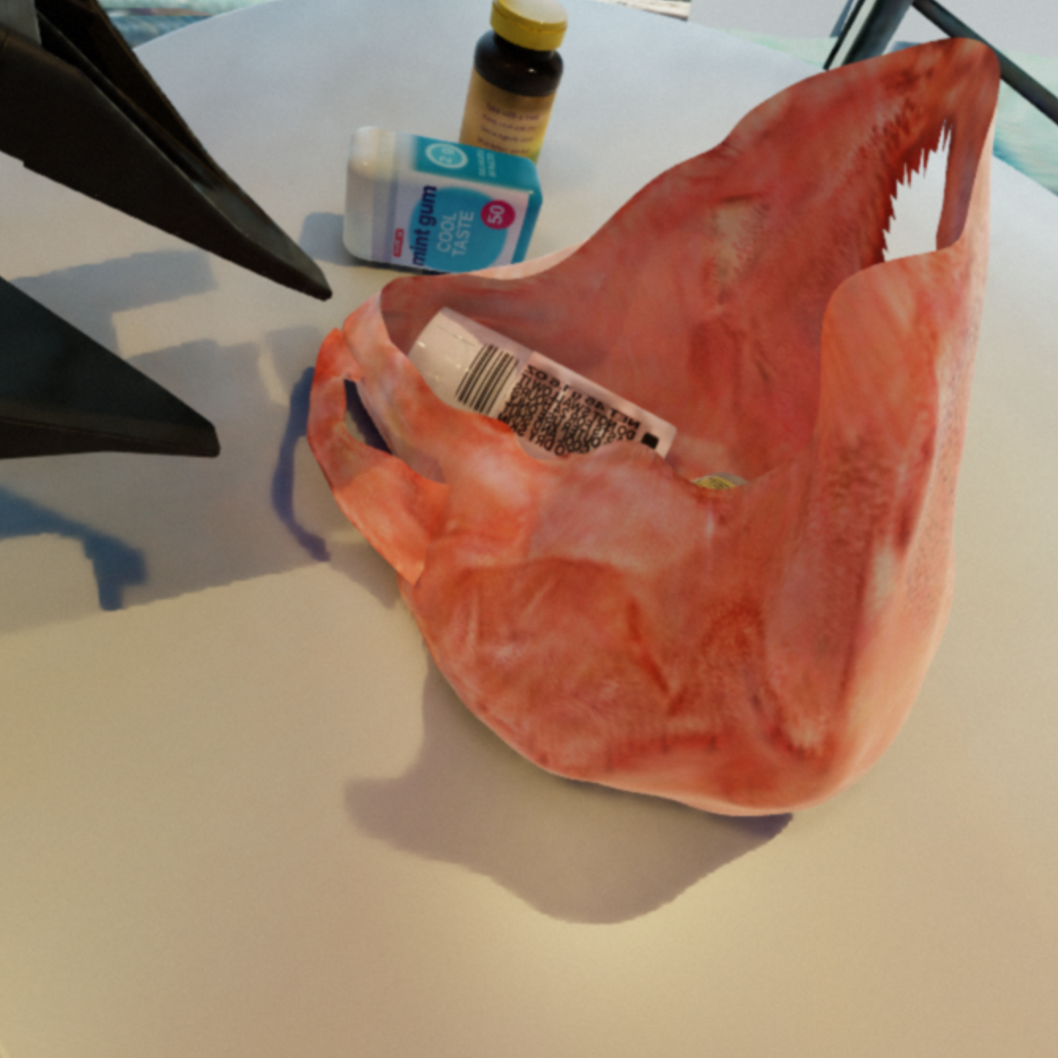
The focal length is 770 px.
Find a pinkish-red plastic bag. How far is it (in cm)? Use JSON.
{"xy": [584, 582], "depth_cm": 22.0}
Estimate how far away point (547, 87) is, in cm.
41.9
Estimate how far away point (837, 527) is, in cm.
15.8
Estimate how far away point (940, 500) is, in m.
0.182
